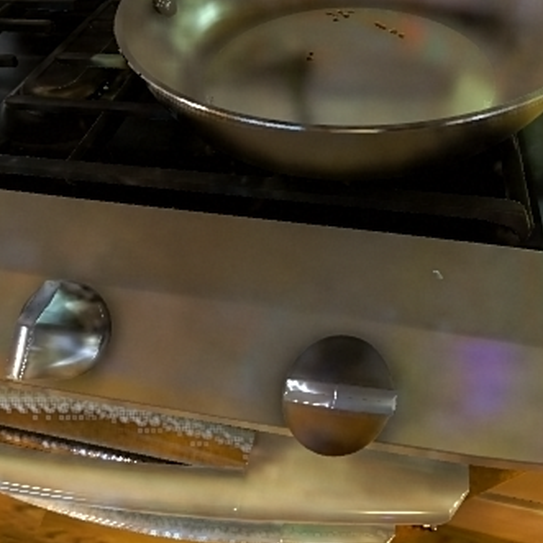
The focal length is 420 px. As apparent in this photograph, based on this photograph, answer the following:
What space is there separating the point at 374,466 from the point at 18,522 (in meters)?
1.092

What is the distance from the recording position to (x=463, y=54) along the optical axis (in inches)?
10.97

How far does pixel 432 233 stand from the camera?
0.836 ft

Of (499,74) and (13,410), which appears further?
(13,410)

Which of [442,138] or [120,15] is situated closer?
[442,138]

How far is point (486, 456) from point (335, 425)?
0.066 m

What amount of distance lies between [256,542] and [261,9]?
20.33 inches

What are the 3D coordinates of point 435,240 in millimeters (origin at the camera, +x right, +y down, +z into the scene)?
(81, -15, 204)

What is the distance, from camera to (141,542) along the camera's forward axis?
936 millimetres

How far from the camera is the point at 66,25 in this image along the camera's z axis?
467mm

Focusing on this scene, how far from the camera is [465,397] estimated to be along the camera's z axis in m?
0.178

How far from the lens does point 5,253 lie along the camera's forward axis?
23.0cm

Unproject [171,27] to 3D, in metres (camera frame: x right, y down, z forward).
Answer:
(-0.067, -0.166, 0.288)

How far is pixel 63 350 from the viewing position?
0.192 m

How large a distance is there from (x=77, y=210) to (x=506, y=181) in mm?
240

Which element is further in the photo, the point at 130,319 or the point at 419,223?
the point at 419,223

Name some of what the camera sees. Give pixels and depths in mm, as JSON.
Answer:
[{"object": "steel frying pan", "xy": [466, 53], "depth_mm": 280}, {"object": "stove knob", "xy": [59, 325], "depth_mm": 192}, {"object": "stove grate", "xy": [117, 112], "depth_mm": 280}]

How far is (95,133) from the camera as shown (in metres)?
0.267
